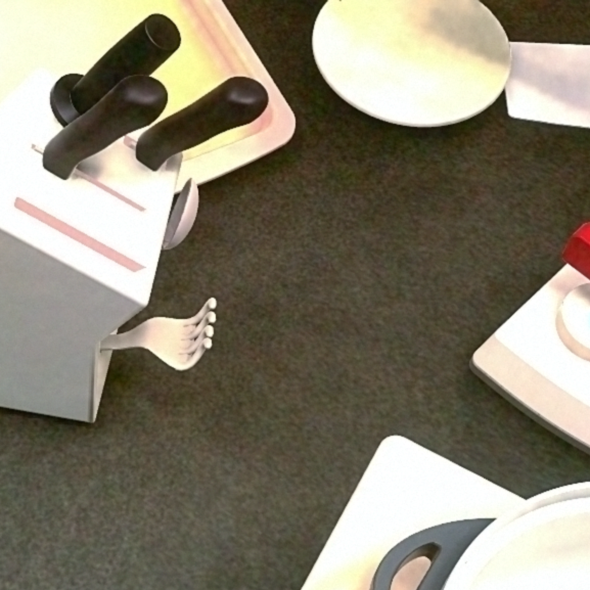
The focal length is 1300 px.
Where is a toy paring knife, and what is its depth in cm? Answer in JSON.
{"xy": [206, 121], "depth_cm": 44.4}
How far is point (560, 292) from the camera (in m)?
0.56
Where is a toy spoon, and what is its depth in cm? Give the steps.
Location: (182, 228)
Edges: (170, 248), (196, 183)
Apparent size = sqrt((196 - 170)^2 + (248 - 183)^2) = 70 px
Physical size ≈ 2.6 cm
Distance from the camera = focal length * physical size / apparent size = 1300 * 2.6 / 70 = 48.3 cm
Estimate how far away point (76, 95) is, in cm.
45.1
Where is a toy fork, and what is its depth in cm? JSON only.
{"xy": [161, 333], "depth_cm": 48.8}
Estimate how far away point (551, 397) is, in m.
0.54
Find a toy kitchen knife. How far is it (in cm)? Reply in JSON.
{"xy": [136, 105], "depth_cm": 40.7}
